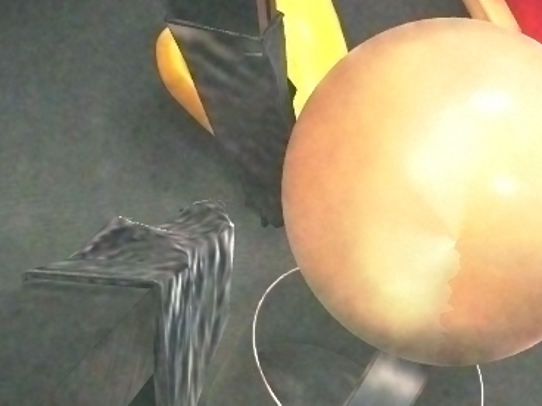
i need the depth for the smooth ovoid near <454, 128>
Report lengths in centimetres. 14.2
Judging from the image, how far is the surface at <100, 58> from the smooth ovoid near <454, 128>? Report lengths in centimetres. 25.0
The surface at <270, 303> and the surface at <187, 18>: which one is nearer to the camera? surface at <187, 18>
Kindly provide the distance between the surface at <128, 325> and the surface at <122, 87>. Report lengths in centimetres. 26.5
Which is at less depth: the surface at <128, 325> or the surface at <5, 74>? surface at <128, 325>
Which of these is closer to the viewer: the surface at <386, 221> or the surface at <122, 87>? surface at <386, 221>
How far does the camera sit from the surface at <100, 58>? Report lengths in centimetres. 38.0
